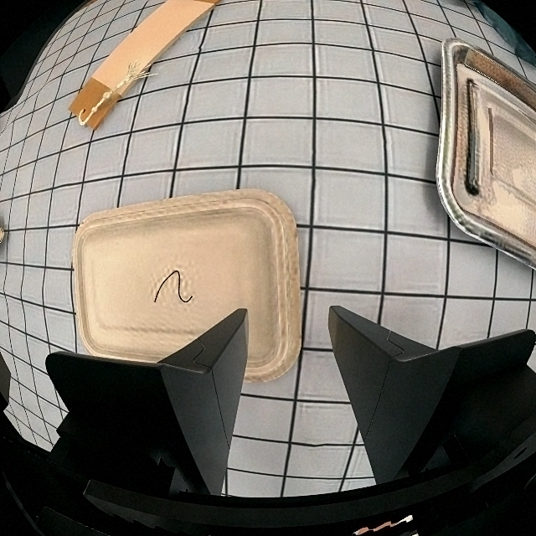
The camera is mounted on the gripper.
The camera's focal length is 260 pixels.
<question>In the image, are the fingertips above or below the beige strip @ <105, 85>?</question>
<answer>Below</answer>
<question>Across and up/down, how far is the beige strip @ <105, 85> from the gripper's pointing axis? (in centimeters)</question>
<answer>Left 16.1 cm, up 16.4 cm</answer>
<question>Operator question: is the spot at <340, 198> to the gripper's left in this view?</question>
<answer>No</answer>
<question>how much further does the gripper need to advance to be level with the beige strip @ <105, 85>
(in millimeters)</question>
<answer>Approximately 120 mm</answer>
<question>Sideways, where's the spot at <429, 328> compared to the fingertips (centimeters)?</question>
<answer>Right 9.8 cm</answer>
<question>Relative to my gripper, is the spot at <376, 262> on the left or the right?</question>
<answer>Right</answer>
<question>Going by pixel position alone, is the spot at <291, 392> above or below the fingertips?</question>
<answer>Below</answer>
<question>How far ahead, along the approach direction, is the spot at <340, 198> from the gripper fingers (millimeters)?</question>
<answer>Approximately 63 mm</answer>
